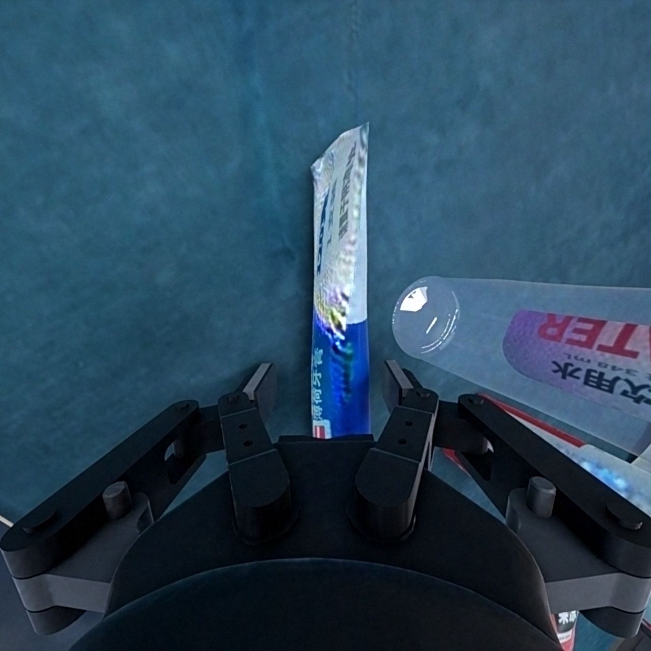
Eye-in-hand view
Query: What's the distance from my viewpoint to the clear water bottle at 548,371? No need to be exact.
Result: roughly 9 cm
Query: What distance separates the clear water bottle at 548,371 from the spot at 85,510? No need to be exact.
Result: roughly 14 cm
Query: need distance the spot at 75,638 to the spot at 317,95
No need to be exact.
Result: roughly 47 cm
